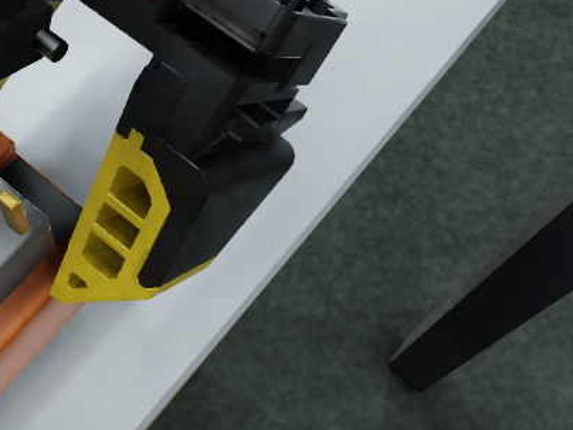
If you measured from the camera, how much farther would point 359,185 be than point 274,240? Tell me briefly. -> Close to 70.4 cm.
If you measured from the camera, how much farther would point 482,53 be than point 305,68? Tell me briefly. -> Close to 89.6 cm.
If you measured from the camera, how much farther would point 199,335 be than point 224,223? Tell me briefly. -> Close to 7.1 cm.
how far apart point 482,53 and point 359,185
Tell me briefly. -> About 24.2 cm, straight-line.
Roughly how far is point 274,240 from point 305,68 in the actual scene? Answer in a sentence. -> It's about 11.1 cm.
